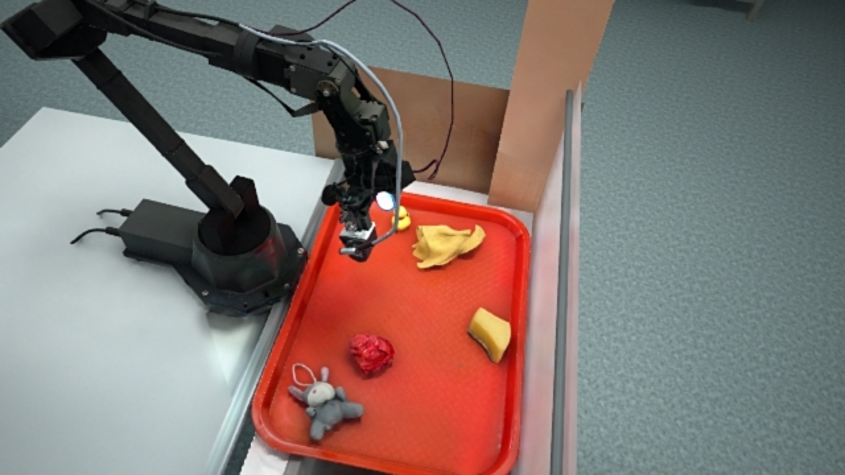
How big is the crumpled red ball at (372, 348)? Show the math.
True size ≈ 5.0 cm
Endpoints: (354, 358), (390, 340)
Size in the image = √((390 − 354)² + (358 − 340)²) = 40 px
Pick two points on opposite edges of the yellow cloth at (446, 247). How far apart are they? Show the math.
True size ≈ 9.0 cm
Endpoints: (411, 247), (474, 247)
Size in the image = 474 − 411 = 63 px
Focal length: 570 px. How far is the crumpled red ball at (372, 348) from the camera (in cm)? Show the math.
Distance from the camera = focal length × true size ÷ size in the image = 570 × 5.0 ÷ 40 = 71.2 cm
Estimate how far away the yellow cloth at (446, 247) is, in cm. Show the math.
Distance from the camera = focal length × true size ÷ size in the image = 570 × 9.0 ÷ 63 = 81.4 cm
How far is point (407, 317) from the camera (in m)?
0.742
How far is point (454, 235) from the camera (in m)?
0.804
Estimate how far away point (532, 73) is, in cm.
70.4
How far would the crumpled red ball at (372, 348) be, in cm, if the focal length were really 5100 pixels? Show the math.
Distance from the camera = focal length × true size ÷ size in the image = 5100 × 5.0 ÷ 40 = 637.5 cm
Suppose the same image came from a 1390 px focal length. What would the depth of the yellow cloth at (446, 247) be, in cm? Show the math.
Distance from the camera = focal length × true size ÷ size in the image = 1390 × 9.0 ÷ 63 = 198.6 cm
